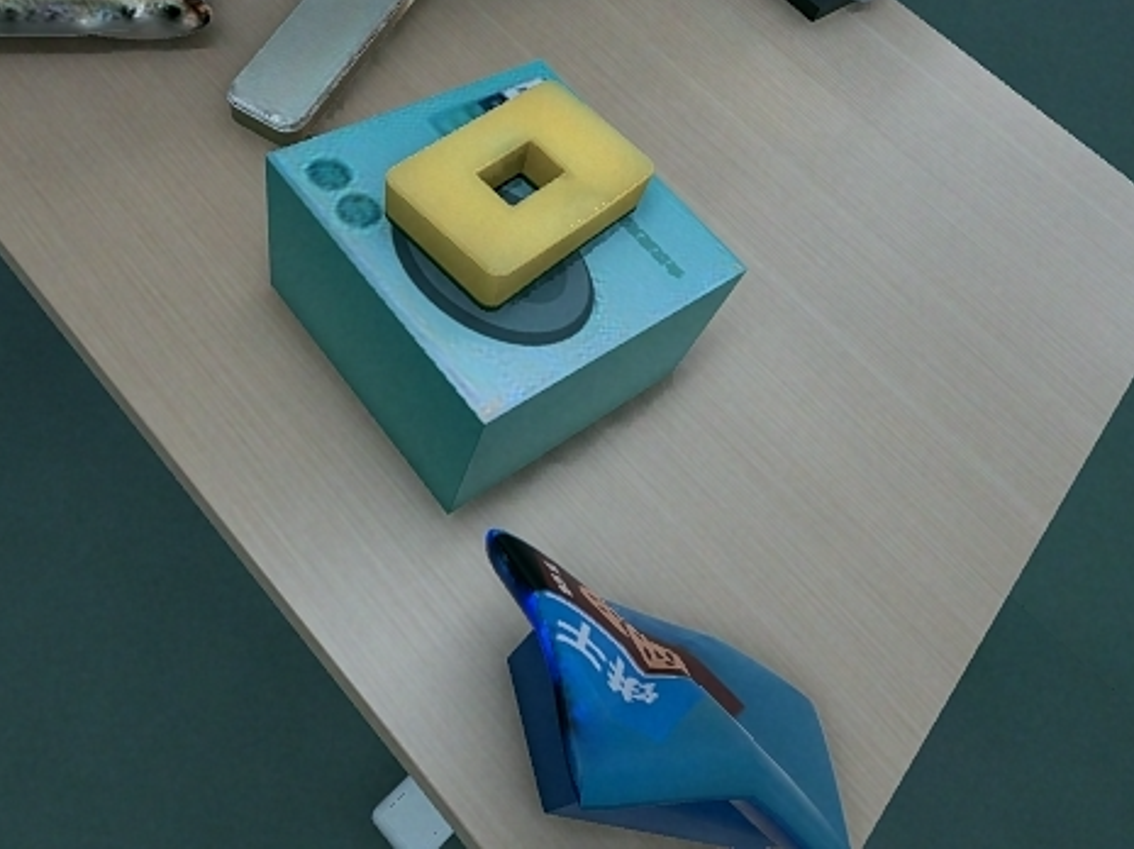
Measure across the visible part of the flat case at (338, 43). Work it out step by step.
Real size ~ 4.9 cm
Edges: (295, 9), (362, 63)
Size in the image = sqrt((362 - 295)**2 + (63 - 9)**2) = 86 px
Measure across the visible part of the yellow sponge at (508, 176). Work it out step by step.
Real size ~ 7.0 cm
Edges: (469, 122), (568, 257)
Size in the image = sqrt((568 - 469)**2 + (257 - 122)**2) = 167 px
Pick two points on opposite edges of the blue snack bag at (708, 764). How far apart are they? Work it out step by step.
Real size ~ 14.2 cm
Edges: (507, 662), (848, 835)
Size in the image = sqrt((848 - 507)**2 + (835 - 662)**2) = 382 px
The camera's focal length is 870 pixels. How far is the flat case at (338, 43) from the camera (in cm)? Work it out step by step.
Depth = focal length * real size / size in the image = 870 * 4.9 / 86 = 49.6 cm
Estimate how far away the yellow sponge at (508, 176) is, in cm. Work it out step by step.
Depth = focal length * real size / size in the image = 870 * 7.0 / 167 = 36.5 cm
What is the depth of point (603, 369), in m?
0.365
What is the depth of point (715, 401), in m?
0.459
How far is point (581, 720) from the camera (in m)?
0.263
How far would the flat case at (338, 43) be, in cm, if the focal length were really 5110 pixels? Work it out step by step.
Depth = focal length * real size / size in the image = 5110 * 4.9 / 86 = 291.2 cm
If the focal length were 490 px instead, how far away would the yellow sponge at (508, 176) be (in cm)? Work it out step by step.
Depth = focal length * real size / size in the image = 490 * 7.0 / 167 = 20.5 cm
